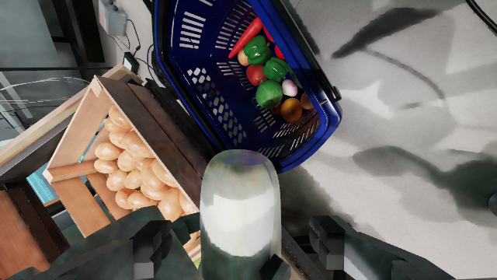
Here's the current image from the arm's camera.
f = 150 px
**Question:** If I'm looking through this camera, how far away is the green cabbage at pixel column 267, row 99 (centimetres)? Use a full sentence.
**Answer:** The estimated depth of the green cabbage at pixel column 267, row 99 from the camera is 52.1 cm.

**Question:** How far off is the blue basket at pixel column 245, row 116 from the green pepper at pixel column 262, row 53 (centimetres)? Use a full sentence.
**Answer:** The estimated distance from the blue basket at pixel column 245, row 116 to the green pepper at pixel column 262, row 53 is 21.9 cm.

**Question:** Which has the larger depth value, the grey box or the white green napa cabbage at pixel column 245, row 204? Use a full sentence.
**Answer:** In terms of distance to the camera, between the grey box and the white green napa cabbage at pixel column 245, row 204 the larger belongs to the grey box.

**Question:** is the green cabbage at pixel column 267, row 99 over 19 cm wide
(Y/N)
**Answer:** N

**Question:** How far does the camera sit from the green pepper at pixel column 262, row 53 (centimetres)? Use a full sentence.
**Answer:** The z-distance from the camera to the green pepper at pixel column 262, row 53 is 49.6 cm.

